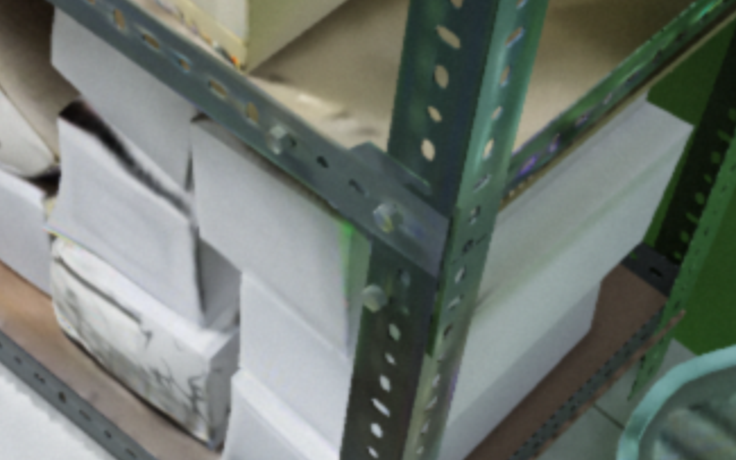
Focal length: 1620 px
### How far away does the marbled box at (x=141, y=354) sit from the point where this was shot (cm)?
111.0cm.

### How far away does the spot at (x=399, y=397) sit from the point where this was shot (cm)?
83.9cm.

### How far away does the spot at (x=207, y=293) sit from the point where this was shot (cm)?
105.0cm.

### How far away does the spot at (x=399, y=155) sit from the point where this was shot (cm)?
72.1cm.

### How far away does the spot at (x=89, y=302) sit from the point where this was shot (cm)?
112.6cm.

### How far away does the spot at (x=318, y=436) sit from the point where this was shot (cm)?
103.6cm.

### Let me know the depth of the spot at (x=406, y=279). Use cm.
77.7cm.

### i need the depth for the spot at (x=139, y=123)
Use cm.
99.9cm.

